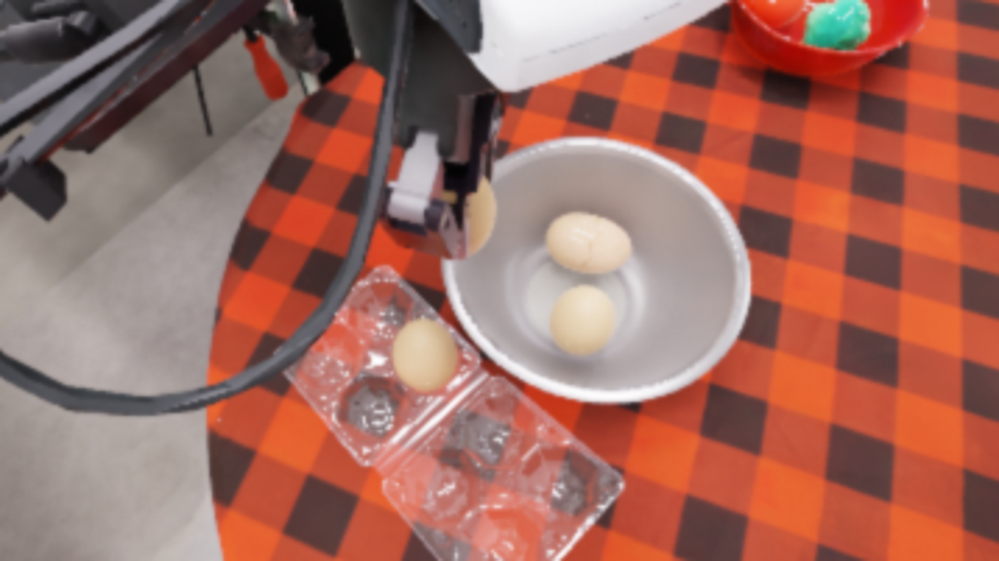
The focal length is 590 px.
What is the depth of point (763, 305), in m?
0.443
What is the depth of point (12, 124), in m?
0.114
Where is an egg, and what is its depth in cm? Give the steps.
Position in the image: (576, 325)
Edges: (583, 284), (583, 354)
Size in pixels = 354 - 284 = 70 px
Physical size ≈ 4.8 cm
Distance from the camera = focal length · physical size / size in pixels = 590 · 4.8 / 70 = 40.5 cm
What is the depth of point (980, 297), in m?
0.437
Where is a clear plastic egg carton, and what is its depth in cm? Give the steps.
Position in the image: (459, 495)
Edges: (388, 499), (500, 376)
Size in pixels = √((500 - 388)² + (499 - 376)²) = 166 px
Physical size ≈ 10.6 cm
Distance from the camera = focal length · physical size / size in pixels = 590 · 10.6 / 166 = 37.7 cm
